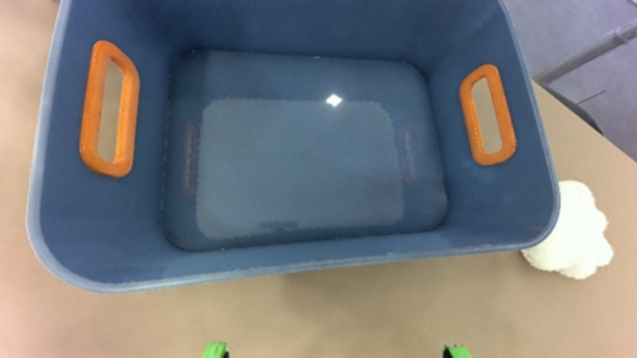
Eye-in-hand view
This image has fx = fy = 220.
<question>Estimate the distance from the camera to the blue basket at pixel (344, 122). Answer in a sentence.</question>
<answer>The depth is 218 mm.</answer>
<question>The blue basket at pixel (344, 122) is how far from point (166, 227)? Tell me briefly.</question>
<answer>Estimated: 178 mm.</answer>
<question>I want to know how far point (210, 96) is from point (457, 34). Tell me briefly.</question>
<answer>~230 mm</answer>
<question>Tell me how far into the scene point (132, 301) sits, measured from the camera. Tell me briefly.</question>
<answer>Looks like 172 mm.</answer>
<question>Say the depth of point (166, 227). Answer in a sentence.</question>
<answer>It's roughly 176 mm from the lens.</answer>
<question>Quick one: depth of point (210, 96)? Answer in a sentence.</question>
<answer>It's roughly 203 mm from the lens.</answer>
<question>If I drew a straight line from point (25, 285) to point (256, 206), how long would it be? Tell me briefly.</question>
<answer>Best guess: 173 mm.</answer>
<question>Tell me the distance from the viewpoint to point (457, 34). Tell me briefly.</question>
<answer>Approximately 200 mm.</answer>
